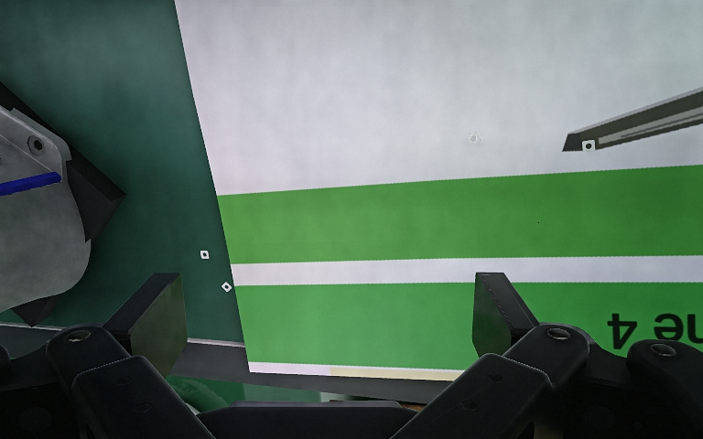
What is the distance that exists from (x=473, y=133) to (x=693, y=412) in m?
0.27

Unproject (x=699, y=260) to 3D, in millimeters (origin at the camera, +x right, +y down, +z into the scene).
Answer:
(212, 25, 333)

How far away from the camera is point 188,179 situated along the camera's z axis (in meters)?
0.42

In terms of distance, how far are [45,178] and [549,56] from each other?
0.36m

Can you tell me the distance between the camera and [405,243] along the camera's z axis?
38.3 centimetres

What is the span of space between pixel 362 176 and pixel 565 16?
0.513 feet

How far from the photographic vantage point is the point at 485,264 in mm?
371

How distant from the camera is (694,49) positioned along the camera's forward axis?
0.30 metres

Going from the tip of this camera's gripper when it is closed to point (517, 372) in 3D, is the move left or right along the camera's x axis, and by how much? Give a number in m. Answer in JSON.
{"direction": "right", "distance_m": 0.034}

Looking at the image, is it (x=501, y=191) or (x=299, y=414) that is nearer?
(x=299, y=414)

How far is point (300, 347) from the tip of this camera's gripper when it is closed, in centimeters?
27.9

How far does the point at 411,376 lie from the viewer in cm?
41.5

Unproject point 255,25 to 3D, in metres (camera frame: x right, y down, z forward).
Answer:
(-0.063, -0.128, 0.360)

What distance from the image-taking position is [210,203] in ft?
1.39

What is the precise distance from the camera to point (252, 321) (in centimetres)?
44.1

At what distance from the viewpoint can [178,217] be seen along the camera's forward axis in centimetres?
43.5

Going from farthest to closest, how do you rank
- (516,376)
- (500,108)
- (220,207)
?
(220,207) → (500,108) → (516,376)

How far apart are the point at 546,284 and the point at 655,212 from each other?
79mm

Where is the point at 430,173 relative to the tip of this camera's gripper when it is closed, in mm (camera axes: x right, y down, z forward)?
(59, -51, 190)

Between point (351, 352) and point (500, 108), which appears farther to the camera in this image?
point (351, 352)

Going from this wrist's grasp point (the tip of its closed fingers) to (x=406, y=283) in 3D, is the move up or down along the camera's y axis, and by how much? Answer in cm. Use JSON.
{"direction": "down", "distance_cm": 2.6}

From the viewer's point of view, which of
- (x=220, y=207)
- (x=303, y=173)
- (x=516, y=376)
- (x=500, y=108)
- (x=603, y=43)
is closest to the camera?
(x=516, y=376)

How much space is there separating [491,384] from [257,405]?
0.04 m

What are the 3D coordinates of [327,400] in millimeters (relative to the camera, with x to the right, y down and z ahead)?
(-21, 157, 475)

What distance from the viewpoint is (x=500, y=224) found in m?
0.36

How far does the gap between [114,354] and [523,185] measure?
0.29m
